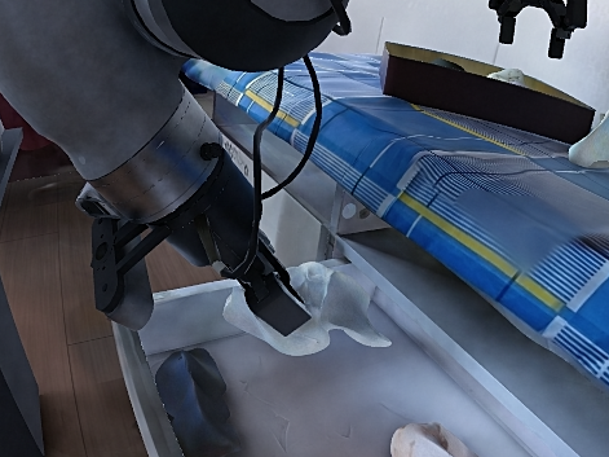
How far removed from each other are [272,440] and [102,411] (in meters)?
0.308

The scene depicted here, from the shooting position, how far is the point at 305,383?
1.532ft

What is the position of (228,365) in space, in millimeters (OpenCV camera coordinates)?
(-85, 148, 478)

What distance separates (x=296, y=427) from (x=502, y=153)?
32.9 cm

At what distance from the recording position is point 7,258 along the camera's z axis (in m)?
0.854

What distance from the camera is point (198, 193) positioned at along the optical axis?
0.291 m

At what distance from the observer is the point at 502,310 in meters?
0.259

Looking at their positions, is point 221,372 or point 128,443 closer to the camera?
point 221,372

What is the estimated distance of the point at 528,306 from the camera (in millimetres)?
246

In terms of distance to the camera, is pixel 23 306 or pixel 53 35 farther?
pixel 23 306

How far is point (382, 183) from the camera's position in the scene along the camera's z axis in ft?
1.246

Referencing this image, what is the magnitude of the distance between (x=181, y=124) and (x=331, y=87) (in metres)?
0.357

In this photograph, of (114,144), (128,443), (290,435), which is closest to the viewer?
(114,144)

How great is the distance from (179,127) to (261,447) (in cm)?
29.2

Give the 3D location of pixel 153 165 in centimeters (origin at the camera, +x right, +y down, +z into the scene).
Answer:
(-8.8, -3.7, 25.5)

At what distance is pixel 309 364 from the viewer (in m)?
0.494

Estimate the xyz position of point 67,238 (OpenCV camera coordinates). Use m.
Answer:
(-0.539, 0.015, 0.947)

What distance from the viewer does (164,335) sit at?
0.476m

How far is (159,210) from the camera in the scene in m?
0.275

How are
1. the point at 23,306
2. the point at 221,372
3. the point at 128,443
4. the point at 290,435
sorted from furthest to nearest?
the point at 23,306 → the point at 128,443 → the point at 221,372 → the point at 290,435

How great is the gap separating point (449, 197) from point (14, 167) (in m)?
0.976

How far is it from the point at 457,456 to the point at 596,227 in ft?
0.727
